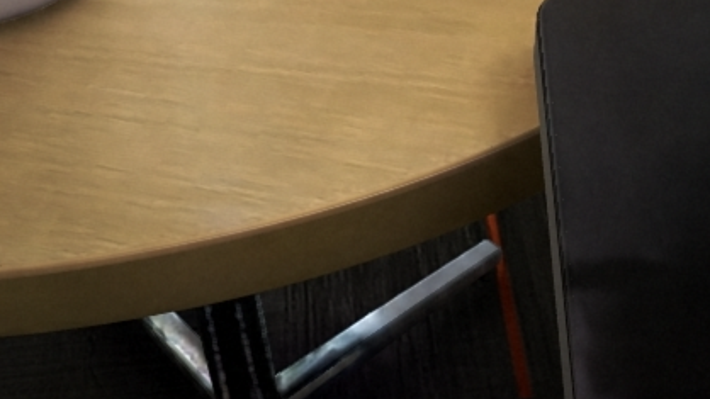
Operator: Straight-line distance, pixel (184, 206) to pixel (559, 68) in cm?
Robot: 11.8 cm
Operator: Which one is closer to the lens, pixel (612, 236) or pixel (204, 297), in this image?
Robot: pixel (612, 236)
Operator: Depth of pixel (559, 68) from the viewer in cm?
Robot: 31.1 cm
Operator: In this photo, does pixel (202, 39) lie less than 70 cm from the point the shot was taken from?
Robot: yes
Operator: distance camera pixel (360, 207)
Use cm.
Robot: 32.5 cm
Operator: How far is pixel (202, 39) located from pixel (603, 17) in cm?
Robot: 14.0 cm
